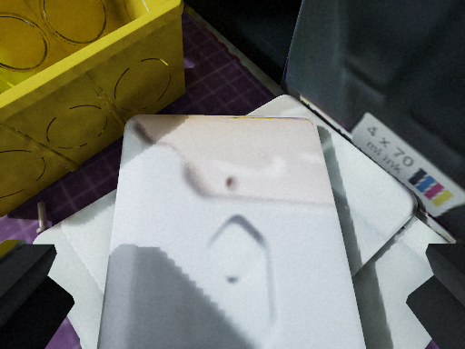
Q1. Relative move from jaws to the spot at pixel (351, 23)? Tell me briefly.
A1. Go 3.3 centimeters right, 6.1 centimeters up and 1.9 centimeters forward.

Q2. Relative move from jaws to the spot at pixel (387, 89)? Tell me briefly.
A2. Go 4.6 centimeters right, 4.3 centimeters up and 1.6 centimeters forward.

Q3. Relative move from jaws to the spot at pixel (42, 124)? Tell me briefly.
A3. Go 6.3 centimeters left, 3.2 centimeters up and 1.2 centimeters forward.

Q4. By how much should the gripper move forward to bring its tips level with the small screw? Tell me briefly.
A4. Looks like 1.9 centimeters.

Q5. Is the small screw to your left, gripper-wise? Yes or no?
A5. yes

